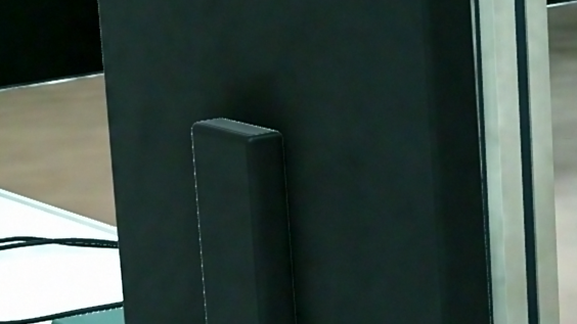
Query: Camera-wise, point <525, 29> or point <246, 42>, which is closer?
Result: Should be point <246, 42>.
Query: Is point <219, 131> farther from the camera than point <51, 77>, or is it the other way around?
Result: Point <51, 77> is the farther one.
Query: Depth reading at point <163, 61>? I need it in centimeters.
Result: About 160 centimeters.
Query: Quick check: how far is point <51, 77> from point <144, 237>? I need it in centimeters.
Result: 158 centimeters or so.
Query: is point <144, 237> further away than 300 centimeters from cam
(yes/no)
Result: no
